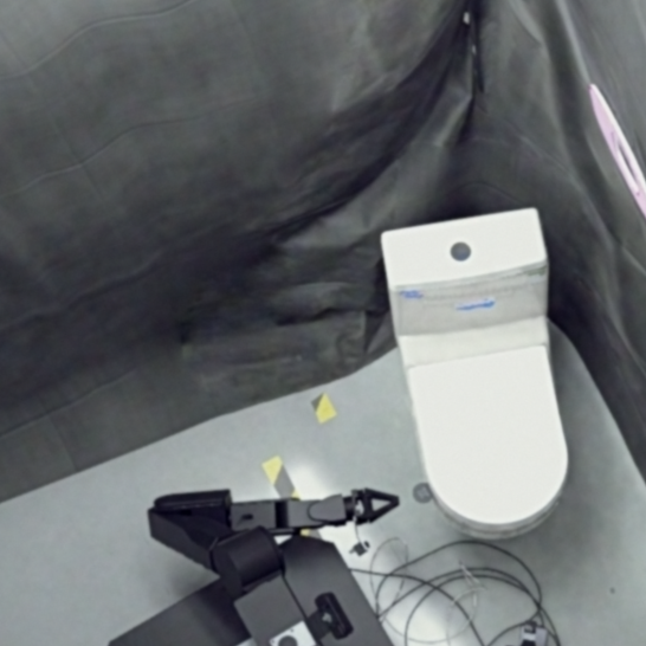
### Please report the distance between the lens and the white toilet lid at (x=478, y=460). Give it in m.
I'd estimate 3.87 m.

### Please estimate how far the spot at (x=556, y=272) lies from the spot at (x=383, y=226). Give it in m.
That's roughly 0.45 m.

### For this image, determine the depth of the toilet tank cover at (x=502, y=236). Give it in m.
3.77 m or so.

### Between the spot at (x=21, y=631) and the spot at (x=6, y=247), which is at greater depth?
The more distant is the spot at (x=21, y=631).

### Depth of the spot at (x=178, y=534) from the viewer? Give it in m.
Roughly 3.80 m.

### distance camera the spot at (x=383, y=226)
Give it in m.
Roughly 4.07 m.

### How long would a straight line from the white toilet lid at (x=478, y=460) to the spot at (x=6, y=247) be? Give it in m.
I get 1.12 m.

